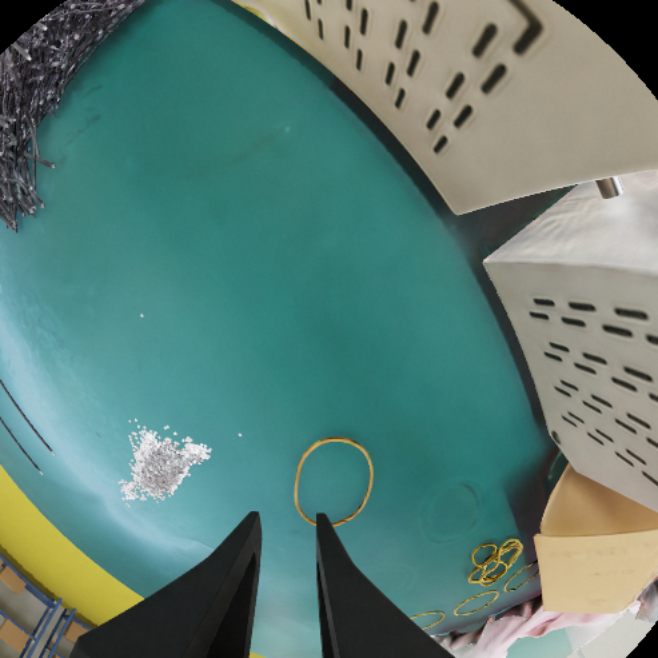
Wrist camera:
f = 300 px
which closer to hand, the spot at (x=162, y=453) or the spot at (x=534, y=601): the spot at (x=162, y=453)
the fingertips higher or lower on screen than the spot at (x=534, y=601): higher
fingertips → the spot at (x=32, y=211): 174 mm
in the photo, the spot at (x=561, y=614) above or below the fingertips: below
